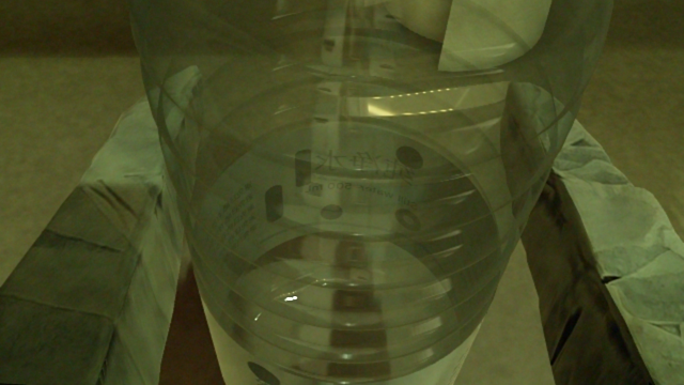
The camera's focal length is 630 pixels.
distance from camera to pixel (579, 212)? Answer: around 0.089 m
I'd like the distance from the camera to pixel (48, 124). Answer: around 0.297 m
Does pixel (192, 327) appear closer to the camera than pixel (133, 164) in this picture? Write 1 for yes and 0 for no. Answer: 0
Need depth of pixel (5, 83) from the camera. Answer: around 0.313 m
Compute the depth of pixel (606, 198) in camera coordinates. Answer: around 0.092 m
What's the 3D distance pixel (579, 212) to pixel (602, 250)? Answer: around 0.008 m
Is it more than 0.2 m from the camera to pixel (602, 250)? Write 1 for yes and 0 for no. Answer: 0
